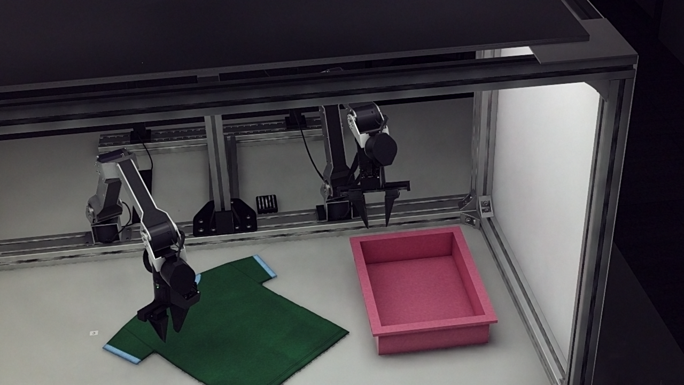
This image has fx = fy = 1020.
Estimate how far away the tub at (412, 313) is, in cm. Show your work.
Physical size ≈ 27.6 cm
Opposite edges: (363, 296), (482, 282)
Size in the image = √((482 − 363)² + (296 − 282)²) = 120 px
Distance = focal length × physical size / size in the image = 1020 × 27.6 / 120 = 234.6 cm
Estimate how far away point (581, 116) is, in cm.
191.5
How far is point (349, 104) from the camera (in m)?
2.288
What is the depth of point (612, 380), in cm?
216.4
